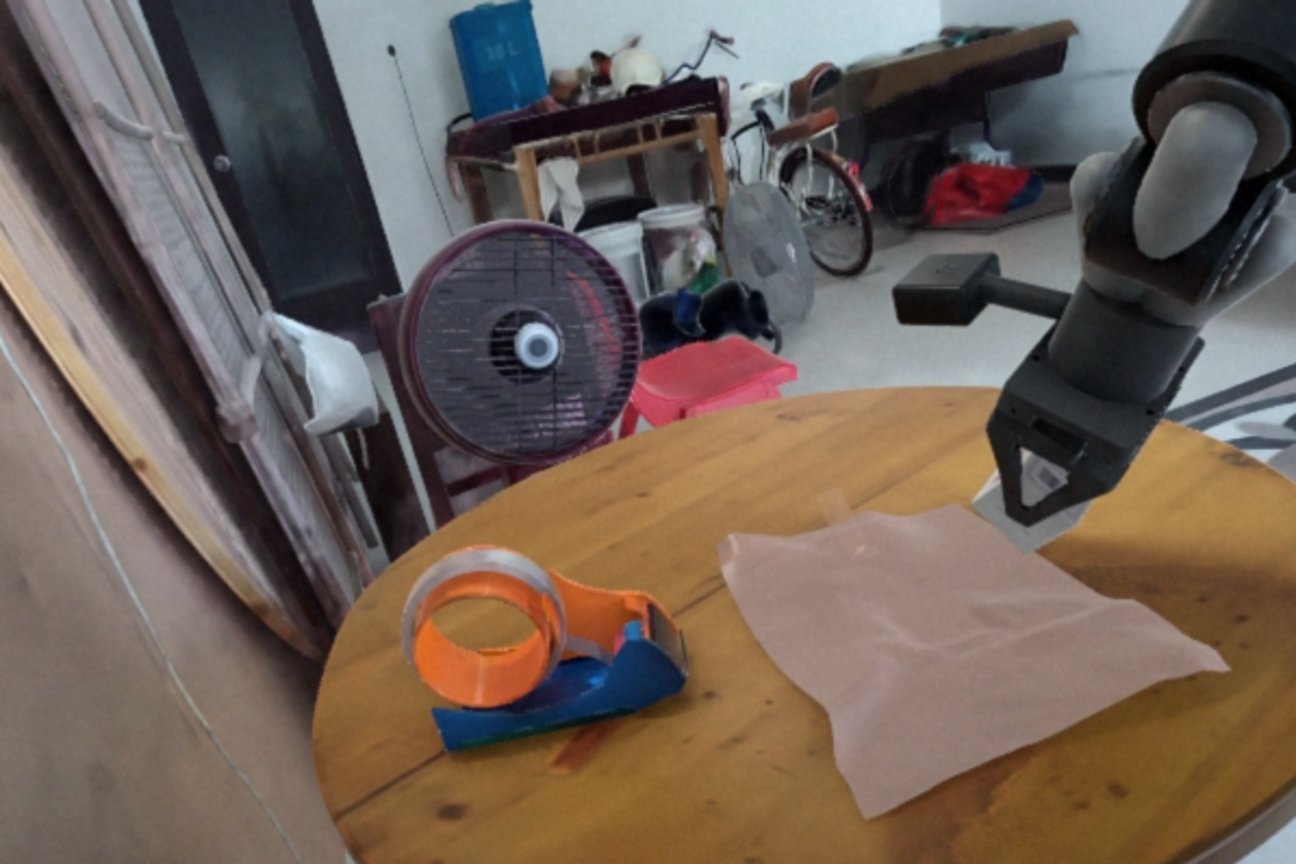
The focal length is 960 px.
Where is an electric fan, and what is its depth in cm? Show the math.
Position in the image: (535, 396)
Edges: (410, 393), (631, 295)
Span in pixels = sqrt((631 - 410)^2 + (393 - 295)^2) = 242 px
Physical span: about 30.7 cm
Depth = focal length * physical span / span in pixels = 960 * 30.7 / 242 = 121.8 cm
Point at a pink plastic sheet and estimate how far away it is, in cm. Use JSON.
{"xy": [958, 648], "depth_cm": 52.3}
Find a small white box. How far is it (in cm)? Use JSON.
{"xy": [1045, 532], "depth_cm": 52.6}
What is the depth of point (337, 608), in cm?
134.8
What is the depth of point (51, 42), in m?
1.035
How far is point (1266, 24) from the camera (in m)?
0.299
